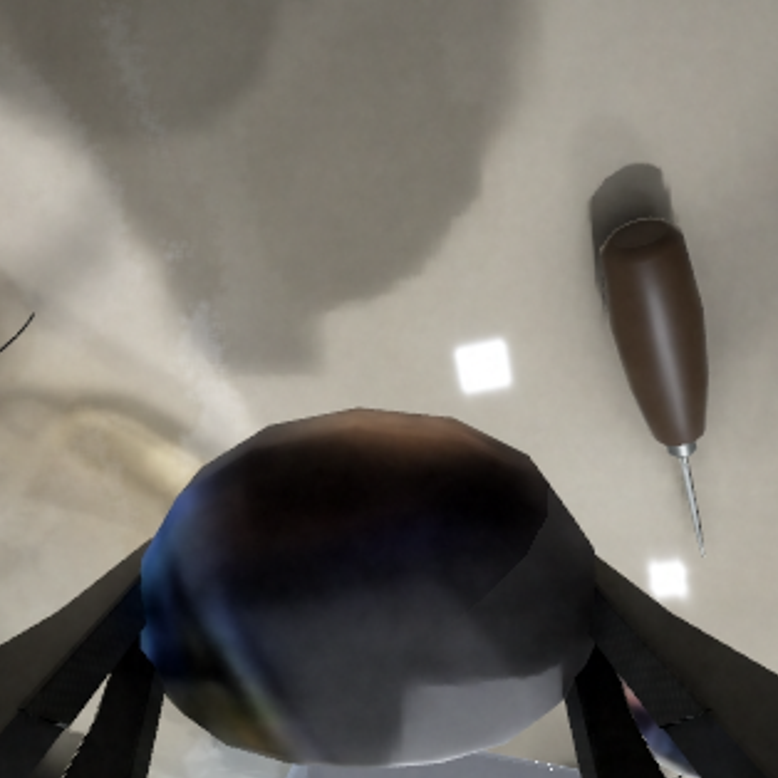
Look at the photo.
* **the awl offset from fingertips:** right 8.7 cm, up 0.4 cm, forward 5.8 cm
